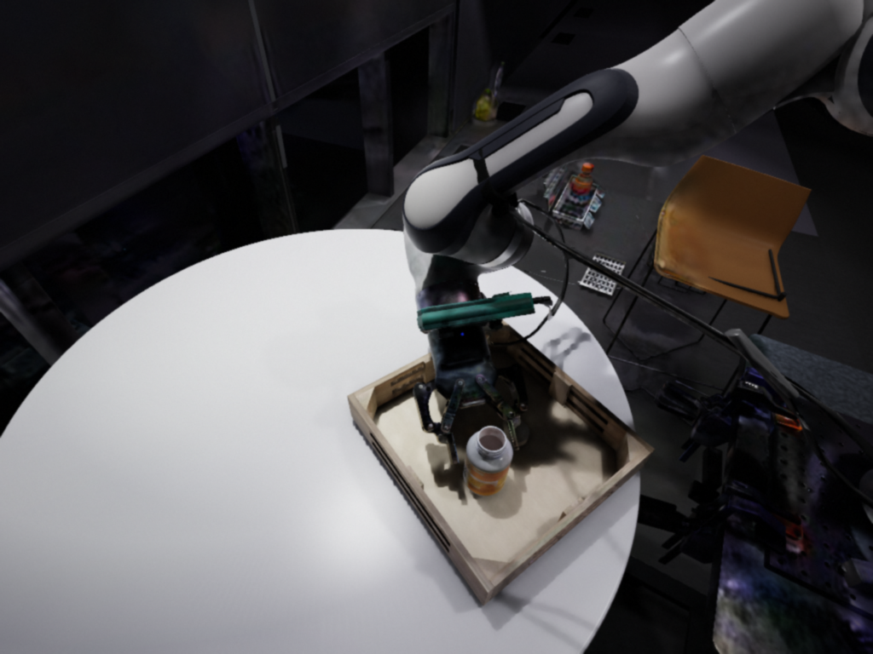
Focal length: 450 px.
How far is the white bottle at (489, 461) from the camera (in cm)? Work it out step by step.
True span ≈ 5.4 cm
Endpoints: (465, 454), (509, 467)
Span in the image = √((509 − 465)² + (467 − 454)²) = 46 px
Depth = focal length × true span ÷ span in the image = 450 × 5.4 ÷ 46 = 52.8 cm
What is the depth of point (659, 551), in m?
1.54
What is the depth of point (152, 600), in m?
0.48
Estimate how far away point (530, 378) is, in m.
0.71
